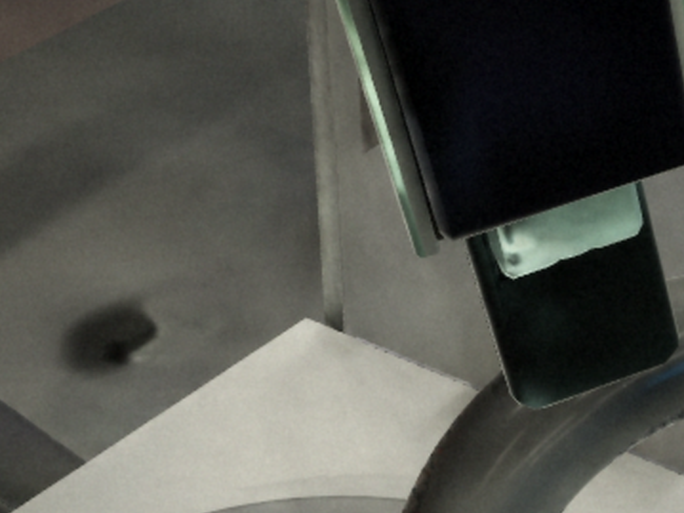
Q1. What's the as-the-crow-flies distance from the spot at pixel (x=429, y=71) to the spot at pixel (x=582, y=367), in millimetres? Format: JSON
A1. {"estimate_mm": 72}

Q2. How much larger is the depth of the spot at pixel (x=250, y=233) than that of the spot at pixel (x=582, y=367), in millimetres? Format: JSON
A2. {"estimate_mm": 1248}

Q3. What depth does the camera see the spot at pixel (x=538, y=46) at, in millimetres? Format: JSON
A3. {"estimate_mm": 215}

Q4. Estimate the distance between the camera and the spot at pixel (x=347, y=16). Measure in millimetres. Format: JSON
A4. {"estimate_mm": 211}

Q5. Between the spot at pixel (x=538, y=46) and the spot at pixel (x=347, y=16), what's the distance, in millimetres? Format: JSON
A5. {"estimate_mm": 19}

Q6. depth from camera for the spot at pixel (x=212, y=452)
Measure in millimetres. Format: JSON
A6. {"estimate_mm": 569}

Q7. i need the depth for the spot at pixel (x=429, y=71)
Measure in millimetres. Format: JSON
A7. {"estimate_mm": 215}

